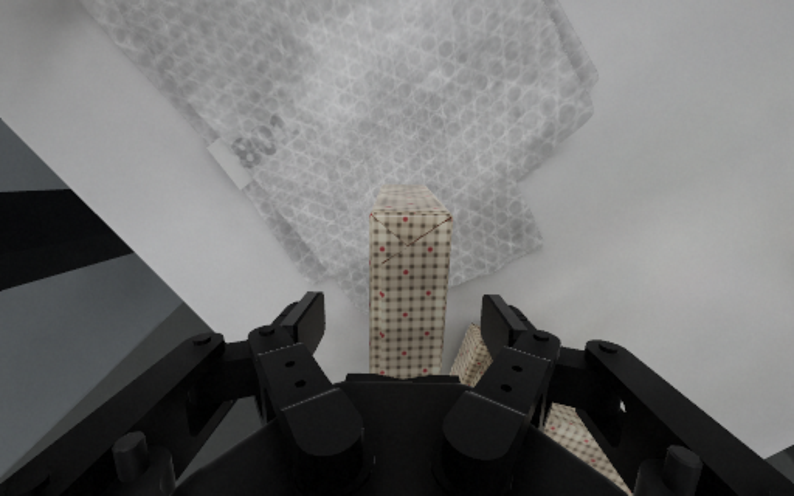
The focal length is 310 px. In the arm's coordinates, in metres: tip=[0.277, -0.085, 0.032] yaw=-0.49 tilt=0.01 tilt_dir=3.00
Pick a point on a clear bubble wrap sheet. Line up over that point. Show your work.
Clear bubble wrap sheet: at (317, 273)
Where the gripper would land: (404, 264)
Error right in the picture ≈ -0.064 m
Error up in the picture ≈ -0.007 m
Picture right, in the arm's axes = (cos(yaw), sin(yaw)) = (cos(-0.49), sin(-0.49)) = (0.882, -0.471)
Picture up, in the arm's axes = (-sin(yaw), cos(yaw)) = (0.471, 0.882)
Move = error right * picture right + error up * picture up = -0.064 * (0.882, -0.471) + (-0.007) * (0.471, 0.882) = (-0.060, 0.024) m
Goal = tip + move = (0.277, -0.085) + (-0.060, 0.024) = (0.217, -0.061) m
Length of the move = sqrt((-0.060)^2 + 0.024^2) = 0.065 m
Already lined up (within 0.02 m)? 0.065 >= 0.02, so no
